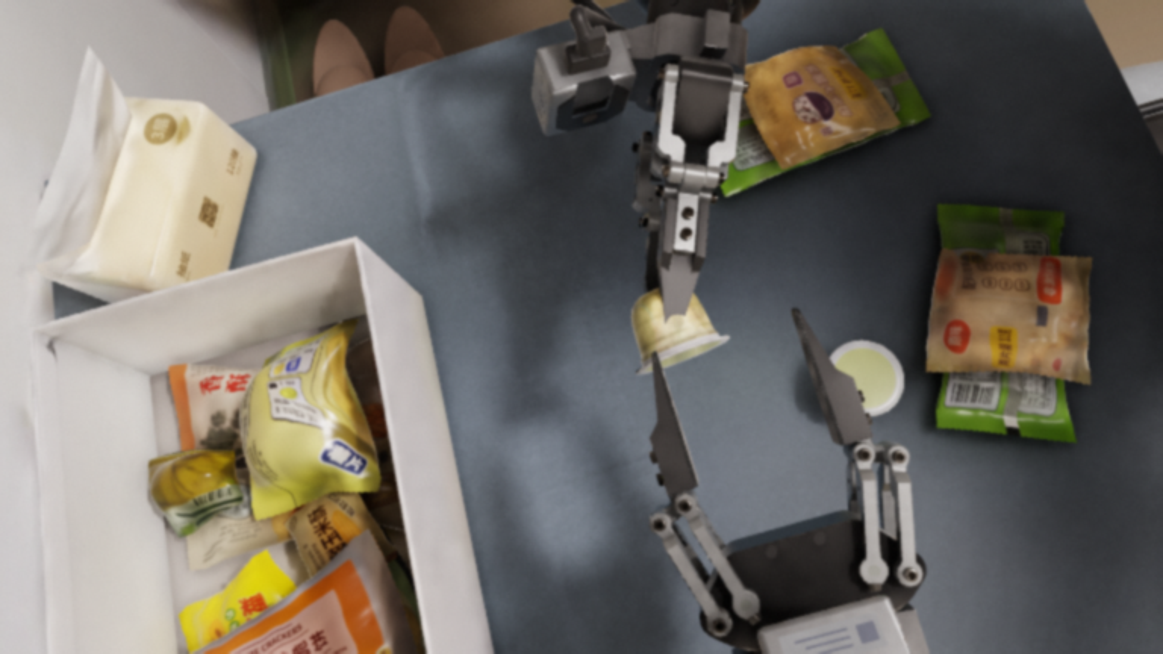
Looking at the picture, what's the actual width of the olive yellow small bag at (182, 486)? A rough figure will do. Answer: 2 in
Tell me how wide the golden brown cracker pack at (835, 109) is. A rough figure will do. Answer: 4 in
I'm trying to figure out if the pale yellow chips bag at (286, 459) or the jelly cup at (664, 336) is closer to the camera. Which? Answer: the jelly cup
